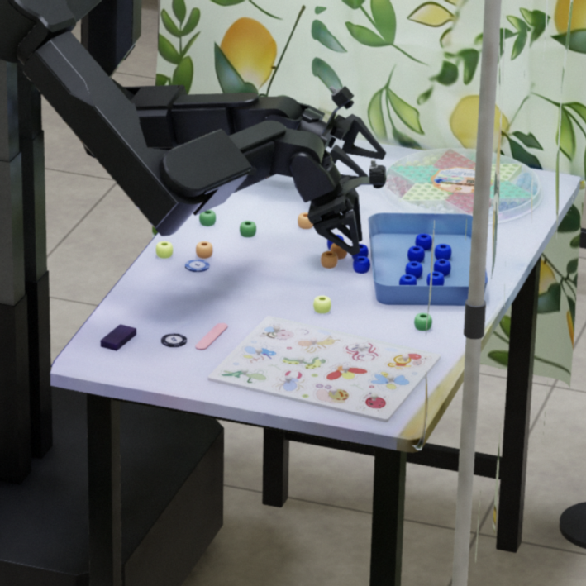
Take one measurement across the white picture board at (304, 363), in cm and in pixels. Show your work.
Physical size ≈ 29.1 cm
Opposite edges: (235, 348), (415, 388)
Size in pixels = sqrt((415 - 235)^2 + (388 - 348)^2) = 184 px
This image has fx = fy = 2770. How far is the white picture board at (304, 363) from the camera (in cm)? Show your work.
Distance = focal length * physical size / size in pixels = 2770 * 29.1 / 184 = 438.1 cm
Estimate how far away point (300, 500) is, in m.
5.286
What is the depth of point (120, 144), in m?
4.178
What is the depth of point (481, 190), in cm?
373.3
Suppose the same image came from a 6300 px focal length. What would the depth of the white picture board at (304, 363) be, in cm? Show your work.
Distance = focal length * physical size / size in pixels = 6300 * 29.1 / 184 = 996.4 cm
